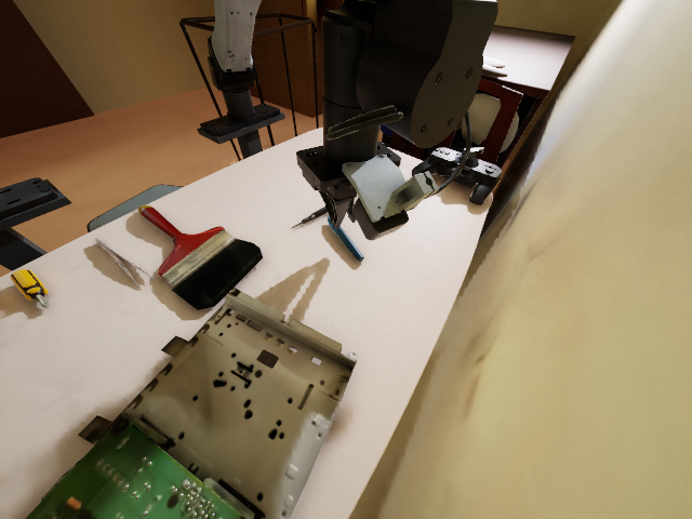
### How far is the game controller seen at (480,169) from where the picture was taken?
44.0 centimeters

### How far into the scene is the paint brush seen at (205,268), counting from the camera?
29.8 centimeters

### What's the depth of the yellow screwdriver seen at (31,291) in this frame?
26.3 centimeters

### What's the camera depth reading for the blue pen seen at (355,253)?
33.1 centimeters

### How far is the surface at (647,444) from where the picture was taken?
7.6 centimeters

### Report the depth value at the surface at (423,35).
12.1 centimeters

### Distance of the surface at (228,467) from the lens?
16.9 centimeters

### Based on this photo, what's the distance between the blue pen seen at (355,253) and the paint brush seen at (205,268)?
19.9 centimeters

